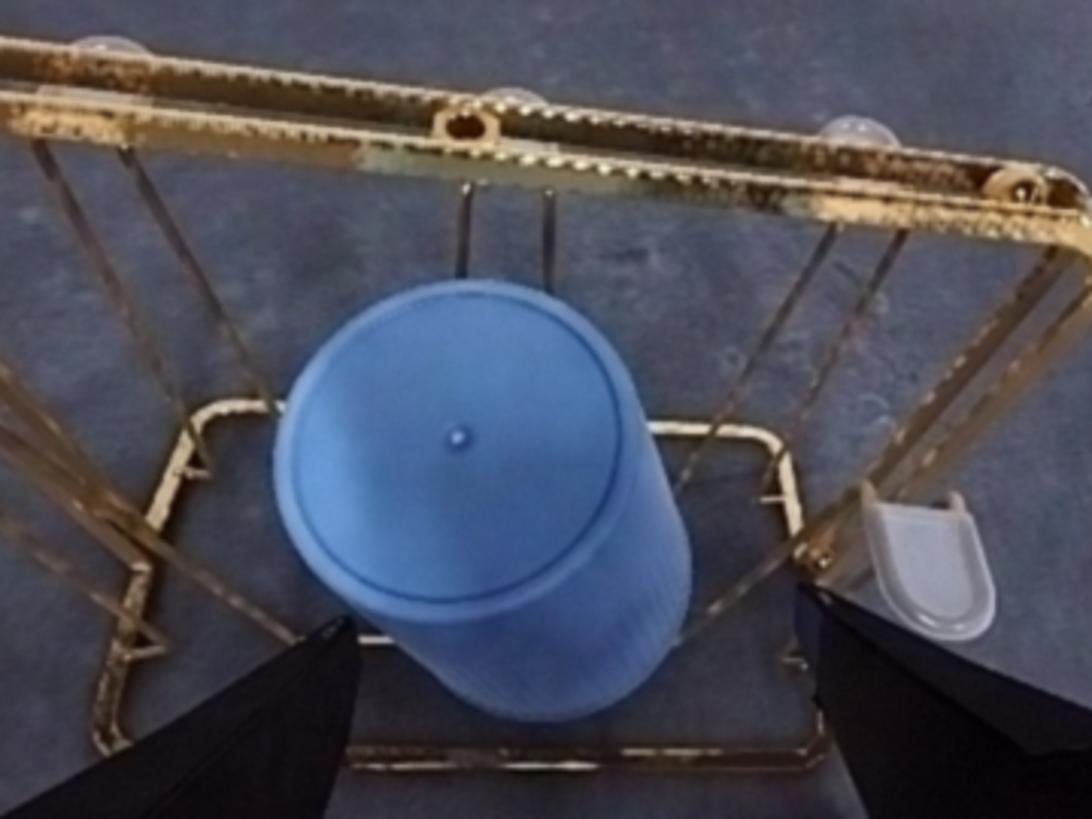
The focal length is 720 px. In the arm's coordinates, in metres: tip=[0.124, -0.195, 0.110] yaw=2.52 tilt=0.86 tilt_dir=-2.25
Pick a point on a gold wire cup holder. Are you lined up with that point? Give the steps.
Gold wire cup holder: pixel (866, 165)
Where the gripper would land if lowered vertically: (564, 716)
Error right in the picture ~ 0.048 m
Error up in the picture ~ 0.062 m
Picture right, in the arm's axes = (cos(yaw), sin(yaw)) = (cos(2.52), sin(2.52)) = (-0.813, 0.582)
Picture up, in the arm's axes = (-sin(yaw), cos(yaw)) = (-0.582, -0.813)
Move = error right * picture right + error up * picture up = 0.048 * (-0.813, 0.582) + 0.062 * (-0.582, -0.813) = (-0.075, -0.022) m
Target = tip + move = (0.124, -0.195) + (-0.075, -0.022) = (0.049, -0.217) m
Distance to move = sqrt((-0.075)**2 + (-0.022)**2) = 0.078 m
Lined up (within 0.02 m)? 0.078 >= 0.02, so no
